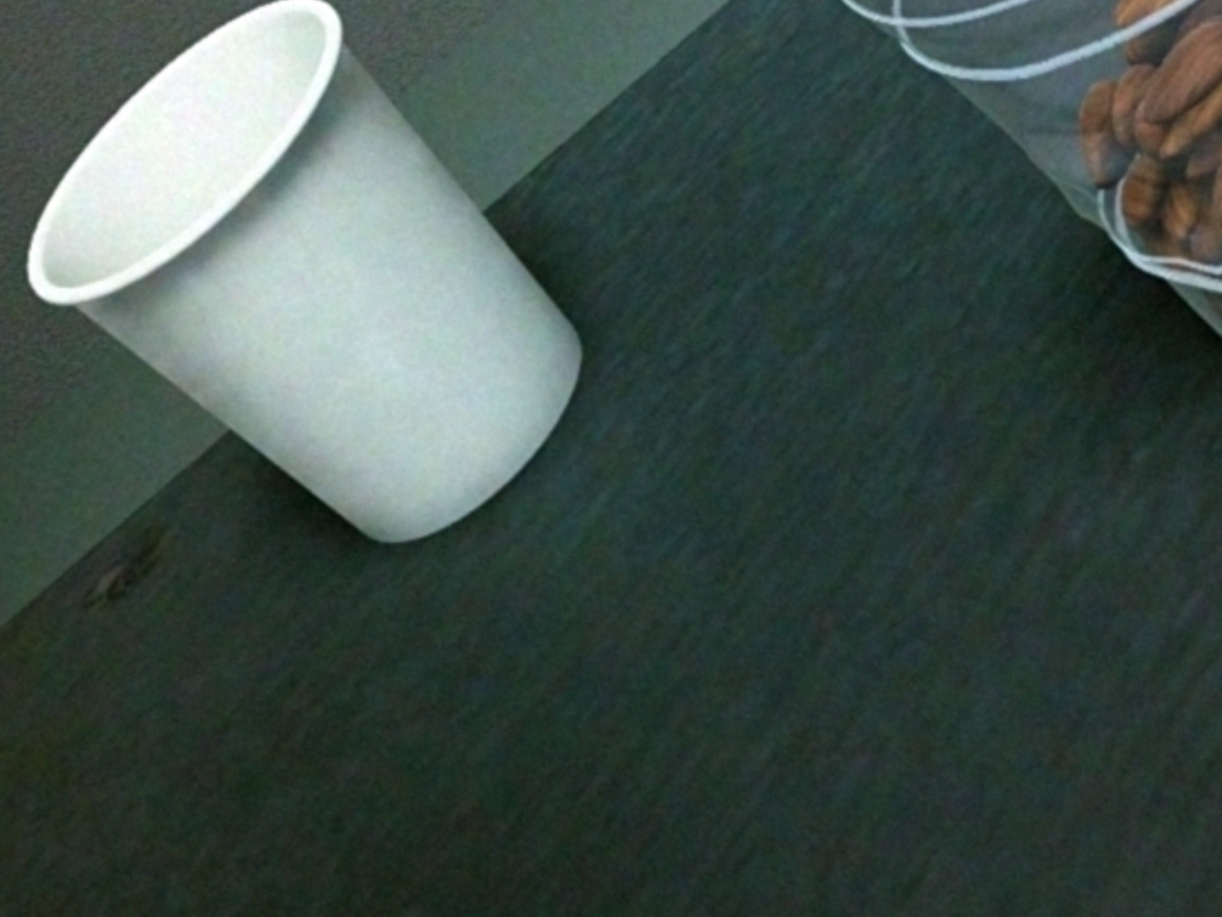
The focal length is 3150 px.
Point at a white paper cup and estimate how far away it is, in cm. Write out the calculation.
Position in the image: (386, 335)
Edge pixels: (132, 98), (511, 477)
Apparent span = √((511 − 132)² + (477 − 98)²) = 536 px
True span ≈ 11.7 cm
Distance = focal length × true span ÷ apparent span = 3150 × 11.7 ÷ 536 = 68.8 cm
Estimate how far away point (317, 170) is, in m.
0.619
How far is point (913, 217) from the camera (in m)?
0.633
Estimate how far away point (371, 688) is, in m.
0.636
